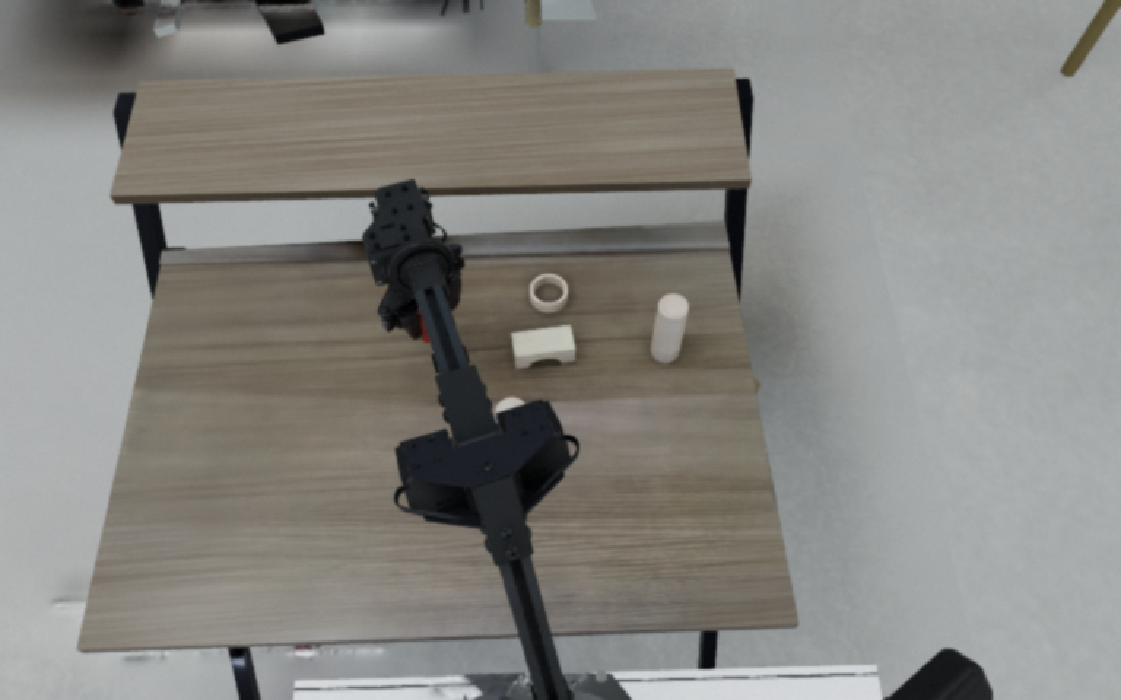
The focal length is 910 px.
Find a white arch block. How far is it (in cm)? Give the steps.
Position in the image: (549, 346)
Opposite edges: (514, 350), (573, 342)
Size in the image = sqrt((573 - 514)**2 + (350 - 342)**2) = 60 px
Physical size ~ 6.0 cm
Distance from the camera = focal length * physical size / size in the image = 910 * 6.0 / 60 = 91.0 cm
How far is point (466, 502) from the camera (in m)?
0.554
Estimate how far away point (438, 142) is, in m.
0.915
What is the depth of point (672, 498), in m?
0.869
